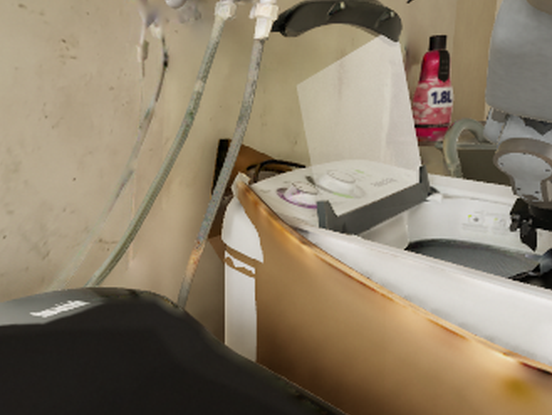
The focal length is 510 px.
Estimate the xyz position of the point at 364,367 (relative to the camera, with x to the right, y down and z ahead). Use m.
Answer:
(0.096, 0.196, 0.679)

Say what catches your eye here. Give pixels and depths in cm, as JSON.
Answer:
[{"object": "thin grey hose", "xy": [205, 229], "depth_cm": 75.2}]

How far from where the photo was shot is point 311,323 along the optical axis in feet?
2.35

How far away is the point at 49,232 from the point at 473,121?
1.21m

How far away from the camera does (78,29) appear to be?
0.64 meters

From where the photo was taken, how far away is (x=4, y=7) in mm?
545

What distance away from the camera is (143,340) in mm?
465

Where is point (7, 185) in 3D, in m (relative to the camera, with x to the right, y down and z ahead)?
(-0.340, -0.028, 0.578)

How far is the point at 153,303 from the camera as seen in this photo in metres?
0.51

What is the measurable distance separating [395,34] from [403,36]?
584mm

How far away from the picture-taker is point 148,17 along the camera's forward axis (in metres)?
0.76

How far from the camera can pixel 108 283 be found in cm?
75.3

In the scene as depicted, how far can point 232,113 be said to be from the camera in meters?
0.98
